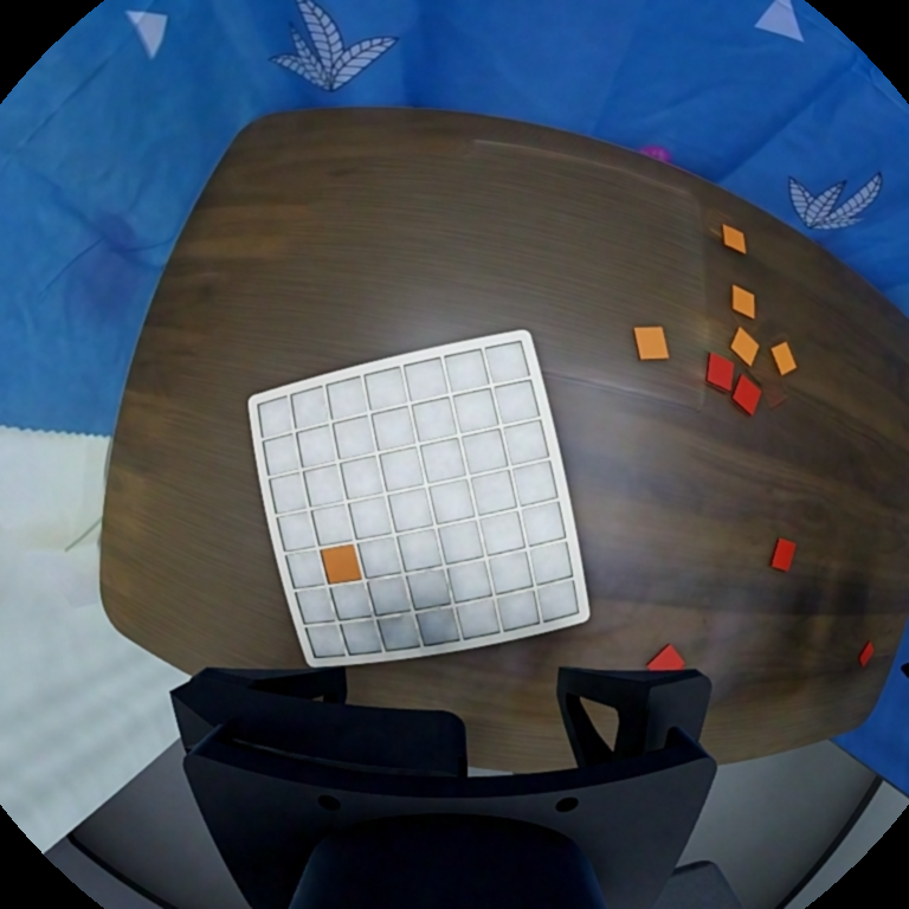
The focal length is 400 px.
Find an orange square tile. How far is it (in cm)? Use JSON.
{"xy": [341, 563], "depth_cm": 26.8}
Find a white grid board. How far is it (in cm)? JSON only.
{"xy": [378, 436], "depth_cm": 27.4}
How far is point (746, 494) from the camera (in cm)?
26.7
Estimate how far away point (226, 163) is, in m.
0.299
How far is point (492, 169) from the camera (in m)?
0.287
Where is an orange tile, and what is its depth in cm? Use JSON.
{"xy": [656, 349], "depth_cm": 27.1}
